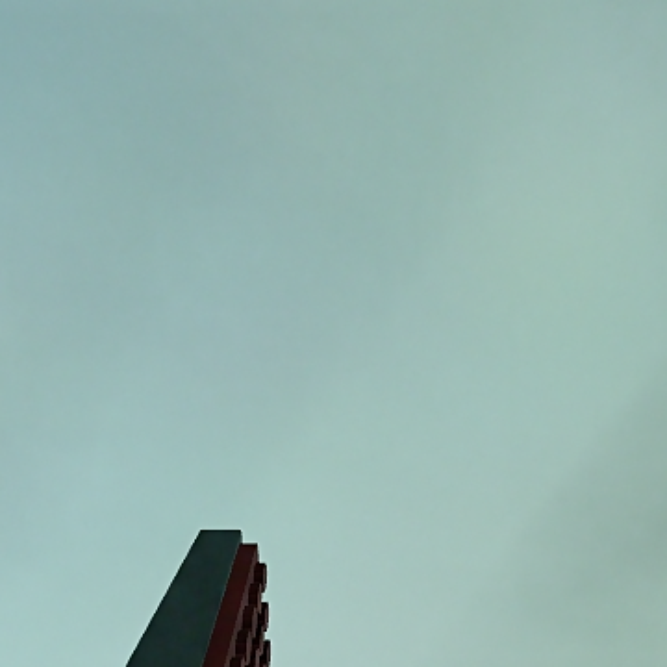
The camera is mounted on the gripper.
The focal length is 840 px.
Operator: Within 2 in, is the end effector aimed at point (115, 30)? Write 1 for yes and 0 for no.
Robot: 0
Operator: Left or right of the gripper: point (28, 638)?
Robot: left
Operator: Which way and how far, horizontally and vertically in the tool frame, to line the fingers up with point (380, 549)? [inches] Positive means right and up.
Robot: -0.5, -2.5
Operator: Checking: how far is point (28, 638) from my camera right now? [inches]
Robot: 9.2
